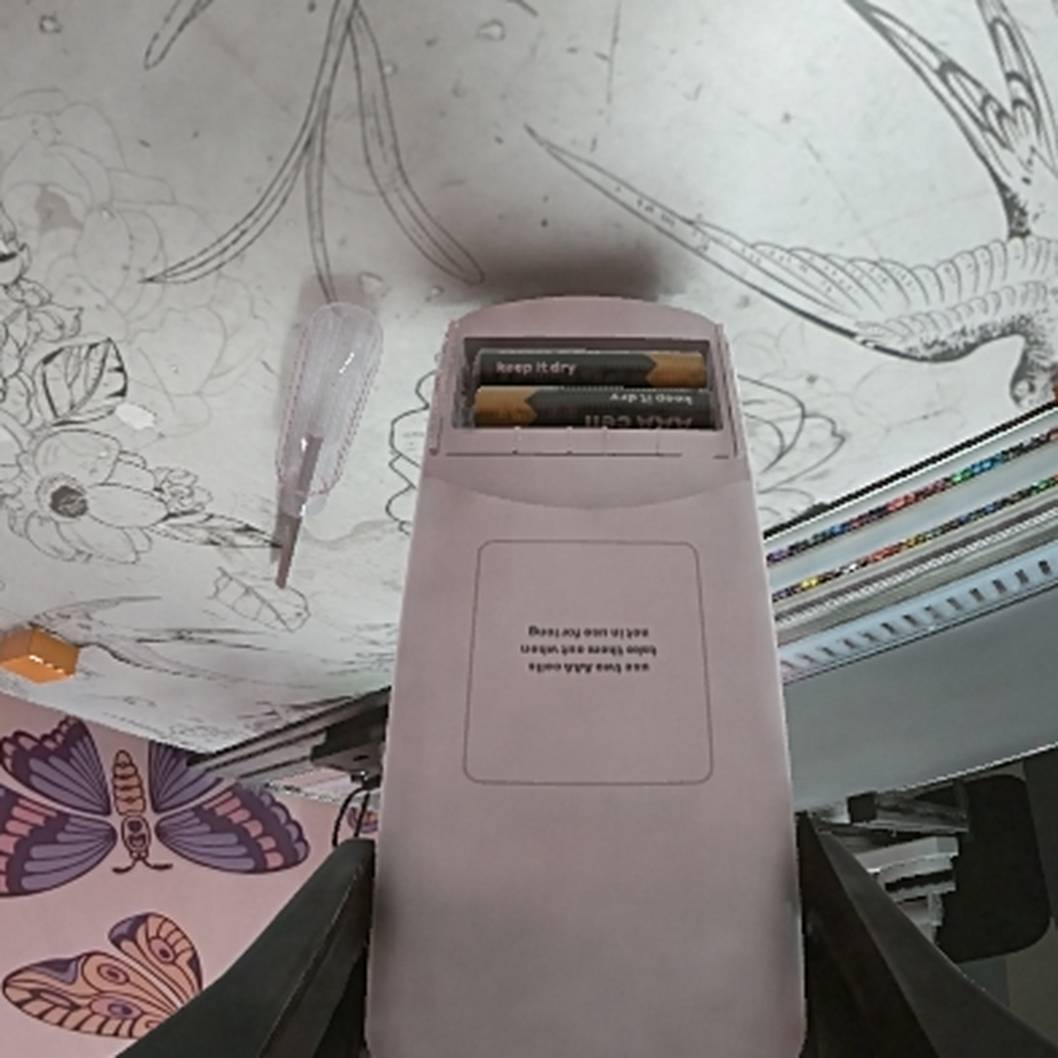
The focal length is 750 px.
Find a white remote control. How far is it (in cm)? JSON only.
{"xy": [641, 662], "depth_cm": 10.2}
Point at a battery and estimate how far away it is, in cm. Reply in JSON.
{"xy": [554, 365], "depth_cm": 13.7}
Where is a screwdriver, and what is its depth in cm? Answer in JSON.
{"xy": [309, 457], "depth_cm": 17.7}
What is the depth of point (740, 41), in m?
0.108
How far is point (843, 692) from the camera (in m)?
0.383
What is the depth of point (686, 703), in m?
0.099
